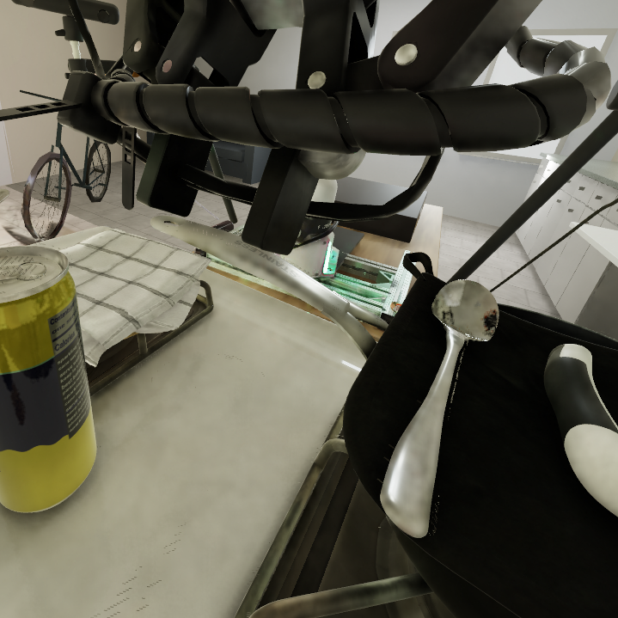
Operator: depth from camera for the spot at pixel (294, 475)
[A] 12.0 centimeters
[B] 25.9 centimeters
[C] 55.7 centimeters
Robot: B
Operator: How far is the spot at pixel (393, 223) away from the silver spoon near (413, 481)?
[A] 189.2 centimeters
[B] 114.4 centimeters
Robot: B
Operator: How far off is the spot at pixel (104, 315) from whoever took this picture?
[A] 39.5 centimeters
[B] 24.6 centimeters
Robot: B
